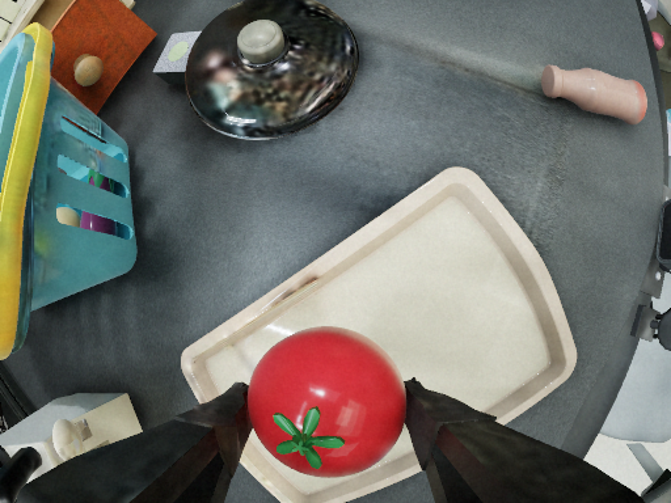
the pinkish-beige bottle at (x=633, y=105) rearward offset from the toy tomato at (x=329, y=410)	45mm.
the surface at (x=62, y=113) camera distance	117mm.
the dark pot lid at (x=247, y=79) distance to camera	158mm.
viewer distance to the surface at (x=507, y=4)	155mm.
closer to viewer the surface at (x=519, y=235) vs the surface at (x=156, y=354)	The surface at (x=519, y=235).
